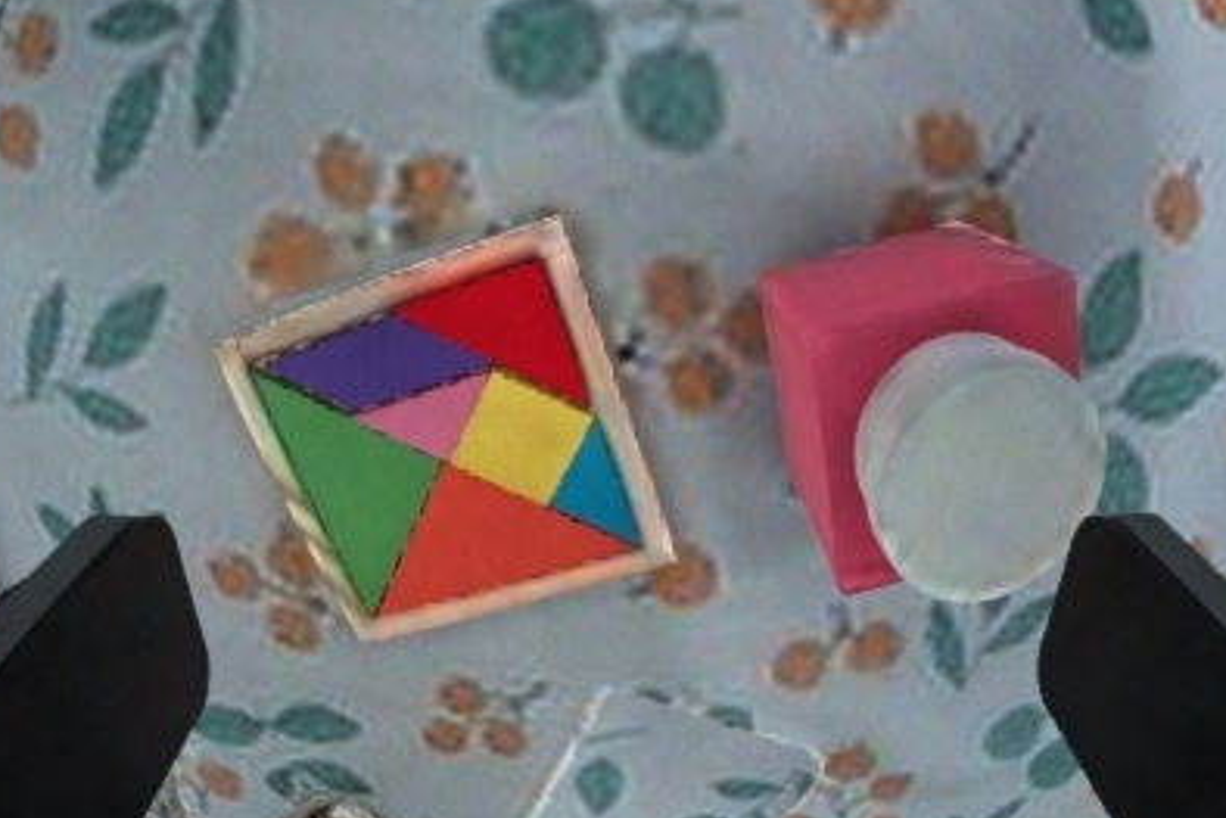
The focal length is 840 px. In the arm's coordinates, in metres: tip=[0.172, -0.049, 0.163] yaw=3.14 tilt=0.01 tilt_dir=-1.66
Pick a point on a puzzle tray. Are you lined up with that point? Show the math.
Puzzle tray: pixel (262, 340)
Spot straight below the gripper: (613, 250)
Offset right in the image ≈ -0.108 m
Offset up in the image ≈ -0.023 m
Image right, in the arm's axes = (cos(yaw), sin(yaw)) = (cos(3.14), sin(3.14)) = (-1.000, 0.002)
Image up, in the arm's axes = (-sin(yaw), cos(yaw)) = (-0.002, -1.000)
Move = offset right × image right + offset up × image up = -0.108 × (-1.000, 0.002) + (-0.023) × (-0.002, -1.000) = (0.108, 0.023) m
Target = tip + move = (0.172, -0.049) + (0.108, 0.023) = (0.280, -0.026) m
Length of the move = √(0.108² + 0.023²) = 0.110 m
Lined up (within 0.02 m)? 0.110 ≥ 0.02, so no
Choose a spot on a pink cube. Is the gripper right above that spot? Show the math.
Pink cube: pixel (981, 281)
Spot straight below the gripper: (613, 250)
Offset right in the image ≈ 0.086 m
Offset up in the image ≈ 0.006 m (as if seen from straight overhead; perspective puts the point's pixel below the landing spot)
Image right, in the arm's axes = (cos(yaw), sin(yaw)) = (cos(3.14), sin(3.14)) = (-1.000, 0.002)
Image up, in the arm's axes = (-sin(yaw), cos(yaw)) = (-0.002, -1.000)
Move = offset right × image right + offset up × image up = 0.086 × (-1.000, 0.002) + 0.006 × (-0.002, -1.000) = (-0.086, -0.006) m
Target = tip + move = (0.172, -0.049) + (-0.086, -0.006) = (0.086, -0.055) m
Length of the move = √((-0.086)² + (-0.006)²) = 0.086 m
Lined up (within 0.02 m)? 0.086 ≥ 0.02, so no
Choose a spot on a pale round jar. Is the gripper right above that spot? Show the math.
Pale round jar: pixel (984, 502)
Spot straight below the gripper: (613, 250)
Offset right in the image ≈ 0.076 m
Offset up in the image ≈ -0.032 m
Image right, in the arm's axes = (cos(yaw), sin(yaw)) = (cos(3.14), sin(3.14)) = (-1.000, 0.002)
Image up, in the arm's axes = (-sin(yaw), cos(yaw)) = (-0.002, -1.000)
Move = offset right × image right + offset up × image up = 0.076 × (-1.000, 0.002) + (-0.032) × (-0.002, -1.000) = (-0.076, 0.032) m
Target = tip + move = (0.172, -0.049) + (-0.076, 0.032) = (0.096, -0.017) m
Length of the move = √((-0.076)² + 0.032²) = 0.082 m
Lined up (within 0.02 m)? 0.082 ≥ 0.02, so no
